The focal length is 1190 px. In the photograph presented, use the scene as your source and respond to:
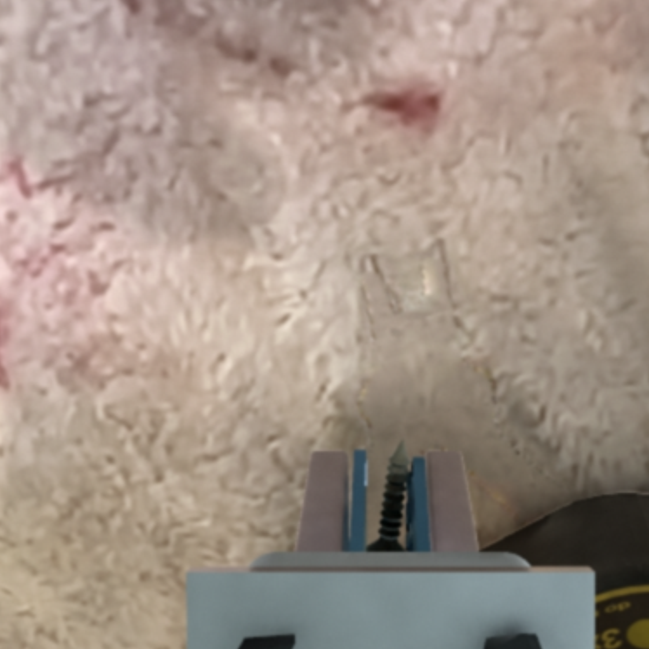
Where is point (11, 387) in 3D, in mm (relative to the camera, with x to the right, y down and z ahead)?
(-69, 14, 267)

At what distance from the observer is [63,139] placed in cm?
24.5

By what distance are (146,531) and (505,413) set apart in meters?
0.090

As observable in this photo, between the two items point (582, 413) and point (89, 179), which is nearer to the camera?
point (89, 179)

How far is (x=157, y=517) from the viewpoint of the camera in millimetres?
285

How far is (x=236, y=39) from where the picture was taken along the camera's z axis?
0.238 meters

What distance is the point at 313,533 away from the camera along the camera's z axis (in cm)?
17.0

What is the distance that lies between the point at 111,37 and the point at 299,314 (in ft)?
0.226

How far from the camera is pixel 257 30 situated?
0.237 meters

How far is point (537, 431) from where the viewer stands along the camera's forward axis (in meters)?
0.272

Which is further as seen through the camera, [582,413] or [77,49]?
[582,413]

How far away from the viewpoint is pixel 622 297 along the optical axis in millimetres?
260

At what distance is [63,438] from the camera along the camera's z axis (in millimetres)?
277

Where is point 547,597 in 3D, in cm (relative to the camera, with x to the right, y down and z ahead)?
(1.5, 1.8, 7.7)

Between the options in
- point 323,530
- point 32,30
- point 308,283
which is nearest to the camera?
point 323,530

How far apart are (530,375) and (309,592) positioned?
19.5cm

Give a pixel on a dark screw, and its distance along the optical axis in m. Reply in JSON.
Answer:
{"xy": [387, 545], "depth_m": 0.194}

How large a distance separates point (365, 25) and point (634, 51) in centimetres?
5.2
